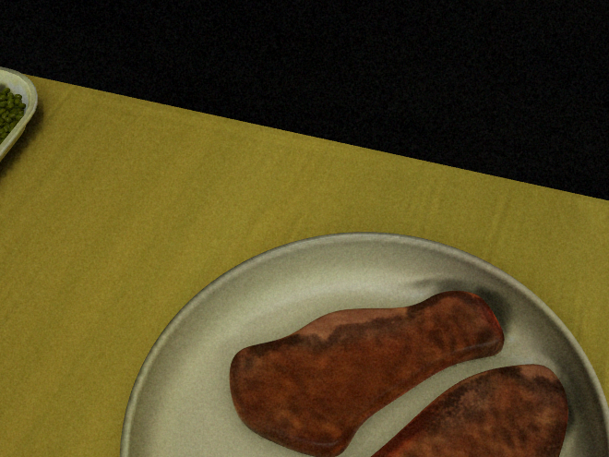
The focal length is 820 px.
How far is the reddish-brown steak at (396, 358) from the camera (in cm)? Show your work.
Physical size ≈ 12.8 cm
Edge pixels: (242, 422), (495, 317)
Apparent size = √((495 - 242)² + (422 - 317)²) = 274 px
Depth = focal length · physical size / apparent size = 820 · 12.8 / 274 = 38.3 cm
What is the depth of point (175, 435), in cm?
36.8
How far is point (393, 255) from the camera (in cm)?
41.8
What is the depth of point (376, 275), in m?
0.422
